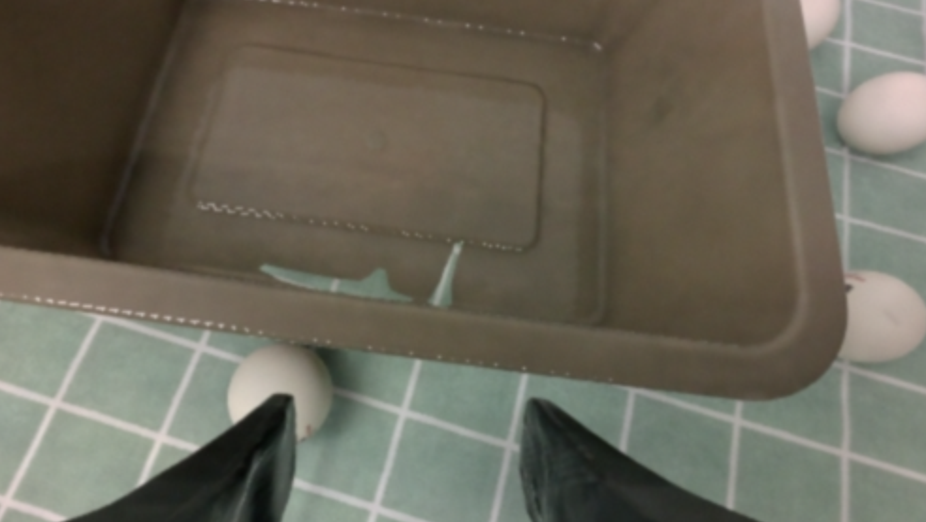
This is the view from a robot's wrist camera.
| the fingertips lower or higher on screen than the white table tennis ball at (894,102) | Lower. |
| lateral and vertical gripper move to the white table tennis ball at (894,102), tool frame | Right: 23.5 centimeters, up: 9.0 centimeters. |
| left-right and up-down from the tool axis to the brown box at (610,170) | Right: 10.4 centimeters, up: 5.8 centimeters. |
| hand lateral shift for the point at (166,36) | Left: 13.0 centimeters. |
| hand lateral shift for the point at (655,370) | Right: 6.5 centimeters. |
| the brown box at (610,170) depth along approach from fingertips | 13.9 centimeters. |
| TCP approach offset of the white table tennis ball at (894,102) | 13.1 centimeters. |
